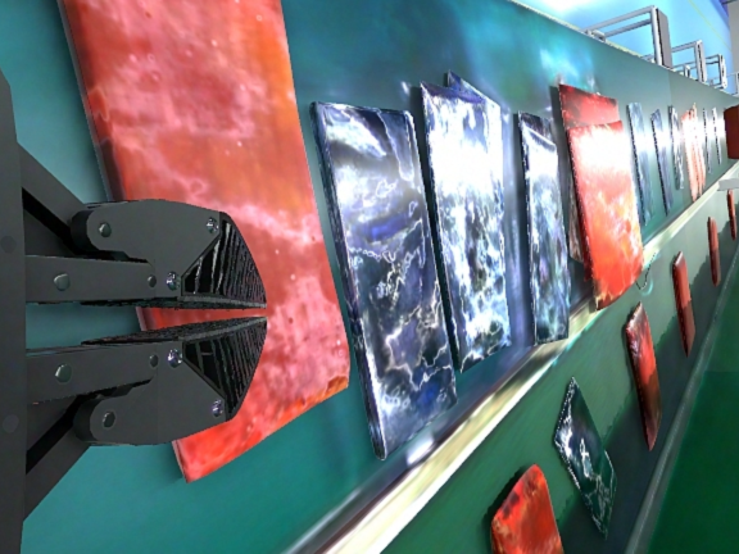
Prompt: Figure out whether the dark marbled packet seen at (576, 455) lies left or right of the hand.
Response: Right, I think.

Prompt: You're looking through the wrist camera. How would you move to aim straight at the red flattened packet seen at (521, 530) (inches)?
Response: 4.3 inches to the right and 6.8 inches down in the tool frame.

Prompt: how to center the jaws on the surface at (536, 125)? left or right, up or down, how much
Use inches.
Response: Shift 5.1 inches to the right and 6.7 inches up.

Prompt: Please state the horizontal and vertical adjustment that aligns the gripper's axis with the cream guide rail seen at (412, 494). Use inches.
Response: The move is 1.6 inches to the right and 4.3 inches down.

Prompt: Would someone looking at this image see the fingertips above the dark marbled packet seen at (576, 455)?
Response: Yes.

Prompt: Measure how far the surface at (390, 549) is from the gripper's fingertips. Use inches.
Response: I'd put it at 7.3 inches.

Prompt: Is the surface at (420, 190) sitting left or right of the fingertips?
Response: right

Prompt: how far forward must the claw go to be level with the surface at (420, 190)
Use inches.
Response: Close to 5.4 inches.

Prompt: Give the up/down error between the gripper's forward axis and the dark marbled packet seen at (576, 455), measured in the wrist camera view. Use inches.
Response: 6.2 inches down.

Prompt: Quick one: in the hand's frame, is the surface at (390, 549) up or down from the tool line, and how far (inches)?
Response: The up/down offset of the surface at (390, 549) from the tool axis, in the end effector's frame, is 5.5 inches down.

